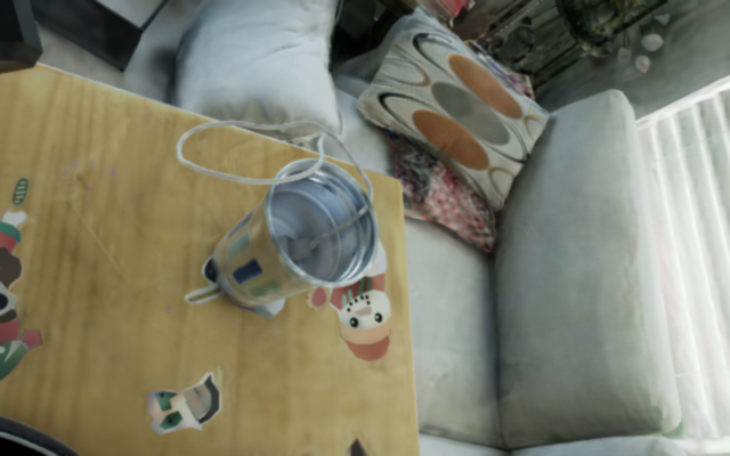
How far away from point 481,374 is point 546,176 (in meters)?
0.519

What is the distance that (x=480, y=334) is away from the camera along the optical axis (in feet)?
4.706

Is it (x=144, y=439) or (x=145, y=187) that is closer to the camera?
(x=144, y=439)

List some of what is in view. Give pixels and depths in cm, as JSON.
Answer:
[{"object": "potted plant", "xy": [598, 10], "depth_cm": 150.9}, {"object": "patterned cushion", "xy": [432, 68], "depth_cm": 141.2}, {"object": "white cable", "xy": [321, 140], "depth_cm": 47.3}]

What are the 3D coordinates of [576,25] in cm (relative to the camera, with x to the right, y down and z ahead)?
(57.1, -54.6, 161.9)

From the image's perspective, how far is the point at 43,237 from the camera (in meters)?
0.432

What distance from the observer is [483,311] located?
4.811ft

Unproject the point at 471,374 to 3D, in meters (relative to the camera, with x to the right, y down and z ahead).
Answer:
(0.244, 0.335, 1.373)

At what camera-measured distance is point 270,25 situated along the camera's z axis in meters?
1.246

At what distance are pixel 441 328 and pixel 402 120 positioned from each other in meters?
0.494

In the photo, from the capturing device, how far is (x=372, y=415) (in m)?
0.553

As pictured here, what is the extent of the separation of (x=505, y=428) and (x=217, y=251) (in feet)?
3.487

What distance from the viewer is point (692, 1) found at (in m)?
1.642

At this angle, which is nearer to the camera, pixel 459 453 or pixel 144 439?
pixel 144 439

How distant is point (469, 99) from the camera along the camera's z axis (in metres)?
1.449

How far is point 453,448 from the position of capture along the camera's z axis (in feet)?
4.251

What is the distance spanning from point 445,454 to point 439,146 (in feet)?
2.292

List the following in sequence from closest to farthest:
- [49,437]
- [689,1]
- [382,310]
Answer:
[49,437], [382,310], [689,1]
